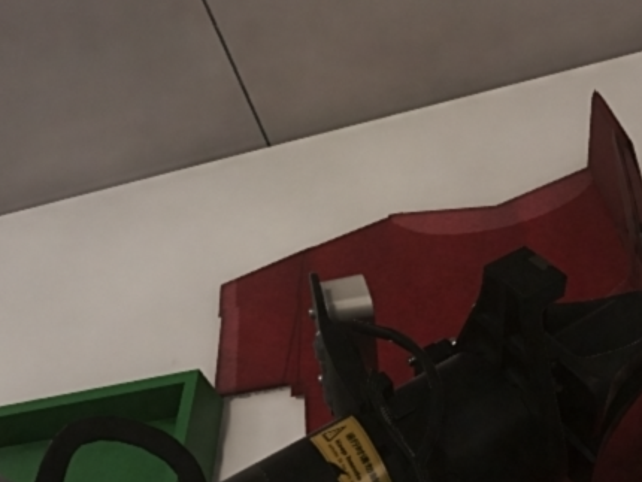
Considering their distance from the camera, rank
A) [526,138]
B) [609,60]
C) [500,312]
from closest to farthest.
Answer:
1. [500,312]
2. [526,138]
3. [609,60]

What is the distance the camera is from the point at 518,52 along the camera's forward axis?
0.55 metres

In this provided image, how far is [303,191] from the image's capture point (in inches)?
21.84

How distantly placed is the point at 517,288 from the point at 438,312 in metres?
0.21

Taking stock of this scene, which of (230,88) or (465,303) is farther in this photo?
(230,88)

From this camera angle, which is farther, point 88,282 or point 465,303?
point 88,282

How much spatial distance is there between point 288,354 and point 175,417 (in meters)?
0.08

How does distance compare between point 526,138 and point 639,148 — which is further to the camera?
point 526,138

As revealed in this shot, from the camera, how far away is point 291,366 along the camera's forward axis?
16.65 inches

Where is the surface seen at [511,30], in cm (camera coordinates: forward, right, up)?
(53.4, 17.0, 18.7)

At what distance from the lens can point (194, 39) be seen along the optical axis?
21.49 inches

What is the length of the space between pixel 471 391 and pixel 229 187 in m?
0.41

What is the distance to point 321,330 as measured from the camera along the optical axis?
0.859 ft

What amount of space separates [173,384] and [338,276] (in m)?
0.14

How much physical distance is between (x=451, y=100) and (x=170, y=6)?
26.9 centimetres

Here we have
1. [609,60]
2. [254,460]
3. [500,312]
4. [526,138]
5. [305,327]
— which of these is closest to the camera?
[500,312]

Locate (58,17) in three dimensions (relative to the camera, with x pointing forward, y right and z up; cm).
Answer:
(53.3, -22.8, 19.5)

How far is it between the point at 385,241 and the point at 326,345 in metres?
0.23

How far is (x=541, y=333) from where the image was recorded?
0.21 metres

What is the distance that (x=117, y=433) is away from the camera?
0.18m

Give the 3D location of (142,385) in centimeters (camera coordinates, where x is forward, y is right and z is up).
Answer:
(40.5, -11.1, -8.9)

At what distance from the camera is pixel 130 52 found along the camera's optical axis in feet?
1.82

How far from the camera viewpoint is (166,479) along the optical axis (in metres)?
0.35
